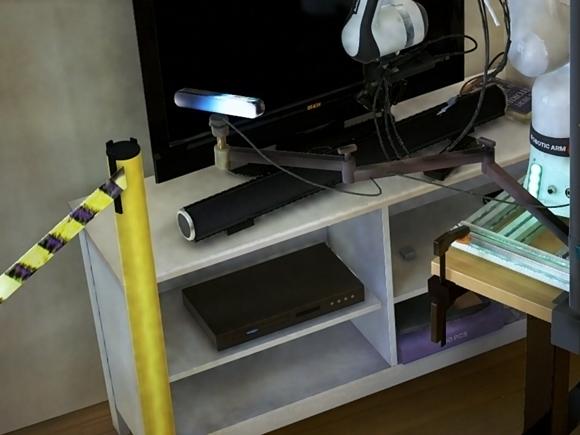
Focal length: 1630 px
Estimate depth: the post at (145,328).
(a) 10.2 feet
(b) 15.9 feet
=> a
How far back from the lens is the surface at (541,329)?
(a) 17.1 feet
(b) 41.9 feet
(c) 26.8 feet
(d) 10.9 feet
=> d
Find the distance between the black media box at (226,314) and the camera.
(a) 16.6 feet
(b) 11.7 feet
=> b
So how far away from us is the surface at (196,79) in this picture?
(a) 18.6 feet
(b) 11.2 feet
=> b
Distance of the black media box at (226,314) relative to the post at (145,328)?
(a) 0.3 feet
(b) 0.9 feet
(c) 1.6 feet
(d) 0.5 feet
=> c
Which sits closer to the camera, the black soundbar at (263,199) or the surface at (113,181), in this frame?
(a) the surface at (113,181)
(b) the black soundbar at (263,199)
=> a
